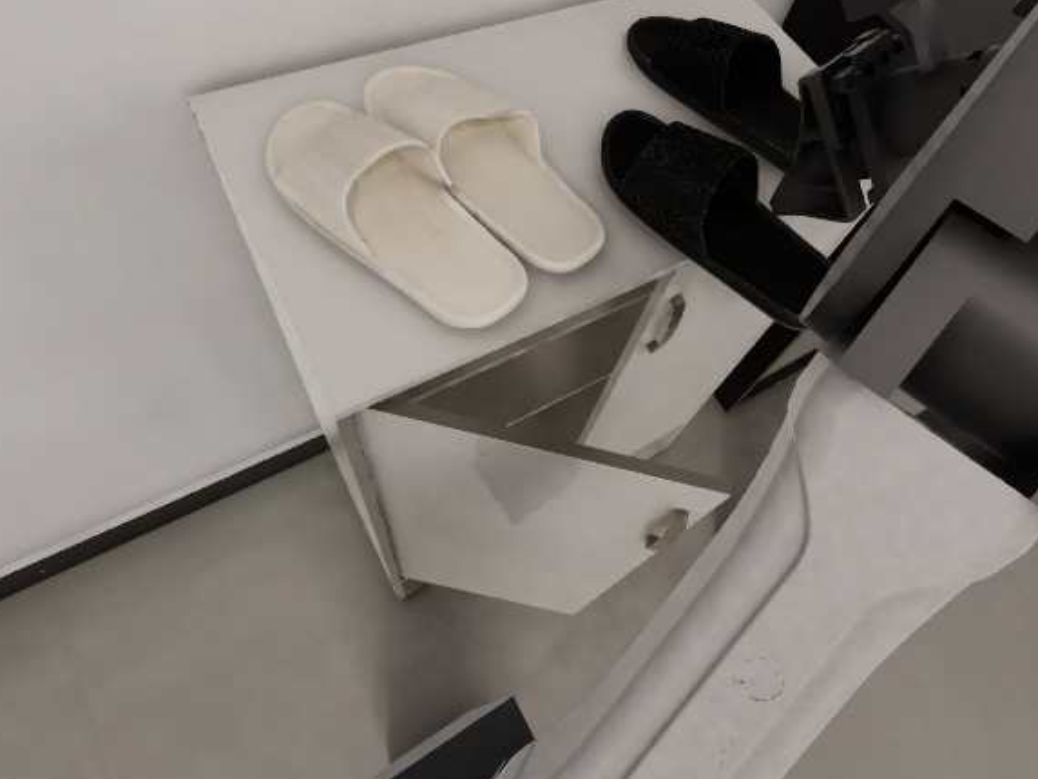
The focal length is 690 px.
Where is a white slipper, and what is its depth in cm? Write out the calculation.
Pixel: (459, 279)
Edges: (362, 262), (438, 157)
Apparent size = √((438 − 362)² + (262 − 157)²) = 130 px
True size ≈ 10.0 cm
Distance from the camera = focal length × true size / apparent size = 690 × 10.0 / 130 = 53.1 cm
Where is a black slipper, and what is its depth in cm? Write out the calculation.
Pixel: (692, 211)
Edges: (686, 256), (756, 158)
Apparent size = √((756 − 686)² + (256 − 158)²) = 120 px
True size ≈ 10.6 cm
Distance from the camera = focal length × true size / apparent size = 690 × 10.6 / 120 = 61.0 cm
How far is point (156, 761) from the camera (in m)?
1.05
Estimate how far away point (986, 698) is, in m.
1.32
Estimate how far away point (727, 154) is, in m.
0.57
